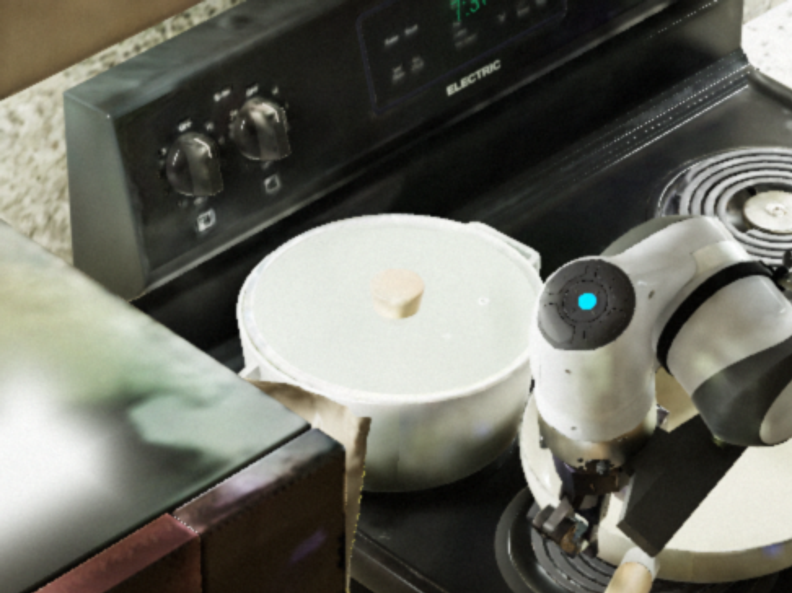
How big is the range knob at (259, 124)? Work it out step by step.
Actual span ≈ 5.2 cm
Opposite edges: (256, 97), (264, 161)
Apparent span = √((264 − 256)² + (161 − 97)²) = 64 px
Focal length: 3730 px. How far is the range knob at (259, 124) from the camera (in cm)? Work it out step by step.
Depth = focal length × actual span ÷ apparent span = 3730 × 5.2 ÷ 64 = 303.1 cm
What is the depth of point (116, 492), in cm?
258.2
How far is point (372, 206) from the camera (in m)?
3.205
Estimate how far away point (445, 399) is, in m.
2.932
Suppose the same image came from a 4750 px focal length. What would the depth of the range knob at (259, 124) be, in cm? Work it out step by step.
Depth = focal length × actual span ÷ apparent span = 4750 × 5.2 ÷ 64 = 385.9 cm
